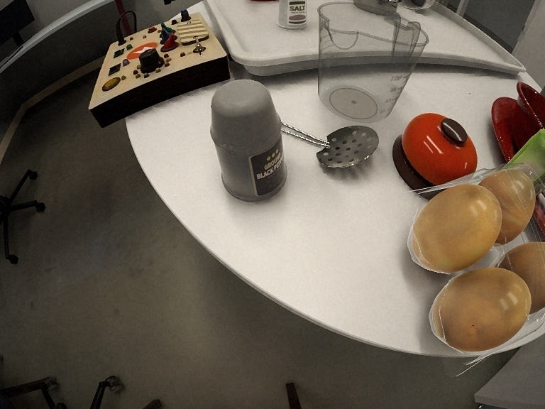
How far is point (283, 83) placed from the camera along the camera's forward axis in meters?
0.219

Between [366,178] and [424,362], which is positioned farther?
[424,362]

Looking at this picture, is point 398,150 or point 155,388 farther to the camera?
point 155,388

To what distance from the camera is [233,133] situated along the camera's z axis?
0.109m

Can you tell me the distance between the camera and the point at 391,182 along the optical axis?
163 mm

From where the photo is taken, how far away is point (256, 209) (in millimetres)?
156

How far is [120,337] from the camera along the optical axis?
0.730m

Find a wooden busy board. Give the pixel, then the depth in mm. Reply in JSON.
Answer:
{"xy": [141, 68], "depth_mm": 194}

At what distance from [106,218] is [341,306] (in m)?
1.188

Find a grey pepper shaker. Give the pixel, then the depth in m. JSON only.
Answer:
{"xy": [249, 174], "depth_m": 0.133}

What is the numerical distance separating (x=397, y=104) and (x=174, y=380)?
985mm

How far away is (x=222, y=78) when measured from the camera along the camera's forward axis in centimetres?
22.1

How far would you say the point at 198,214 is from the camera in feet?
0.509

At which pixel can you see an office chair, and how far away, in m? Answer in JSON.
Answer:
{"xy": [99, 394], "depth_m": 0.530}

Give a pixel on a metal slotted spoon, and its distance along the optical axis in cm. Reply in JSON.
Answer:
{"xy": [348, 130], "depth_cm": 17.8}

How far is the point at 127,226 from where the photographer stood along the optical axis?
0.953 m

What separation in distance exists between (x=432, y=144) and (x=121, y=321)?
1.068 metres

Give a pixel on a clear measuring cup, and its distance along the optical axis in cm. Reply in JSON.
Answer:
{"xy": [357, 64], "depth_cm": 13.4}

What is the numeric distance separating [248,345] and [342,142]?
783 mm

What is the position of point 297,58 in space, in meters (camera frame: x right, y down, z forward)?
(0.023, -0.135, 0.198)

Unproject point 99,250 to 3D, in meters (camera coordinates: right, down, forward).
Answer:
(-0.783, 0.207, 0.900)

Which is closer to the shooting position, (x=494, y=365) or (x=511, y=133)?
(x=511, y=133)
